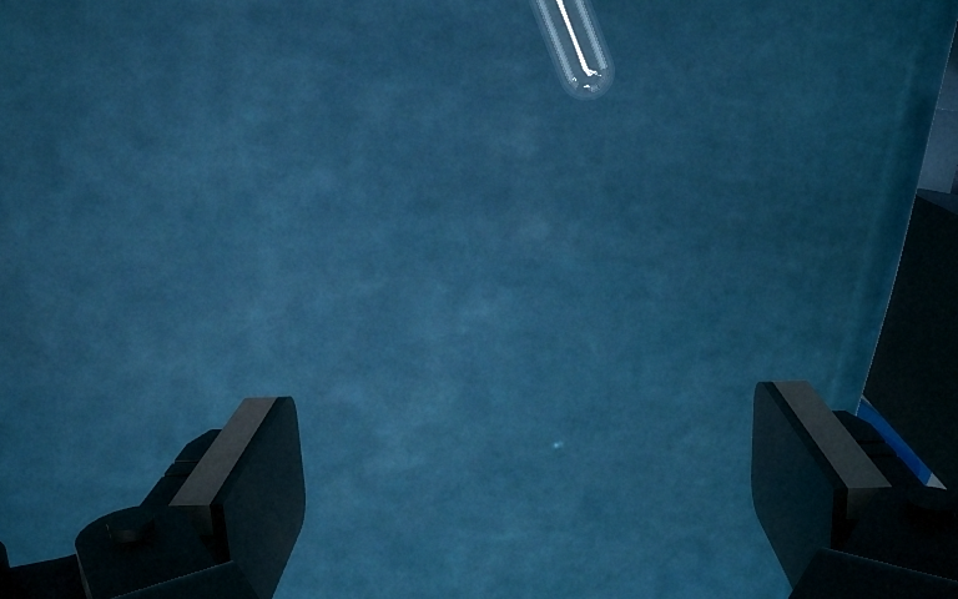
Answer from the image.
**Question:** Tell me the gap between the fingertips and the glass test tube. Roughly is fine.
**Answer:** It's 21 cm.

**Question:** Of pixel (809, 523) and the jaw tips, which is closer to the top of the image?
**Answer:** The jaw tips are nearer the top of the image than pixel (809, 523).

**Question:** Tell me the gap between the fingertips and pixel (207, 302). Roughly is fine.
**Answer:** It's 26 cm.

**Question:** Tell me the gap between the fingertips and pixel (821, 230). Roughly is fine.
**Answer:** It's 25 cm.

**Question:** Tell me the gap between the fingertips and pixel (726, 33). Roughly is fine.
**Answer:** It's 24 cm.

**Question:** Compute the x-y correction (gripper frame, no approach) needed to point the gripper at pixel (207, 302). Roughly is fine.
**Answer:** You'd move 12 cm left and 5 cm down.

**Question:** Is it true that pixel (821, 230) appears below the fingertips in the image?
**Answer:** No.

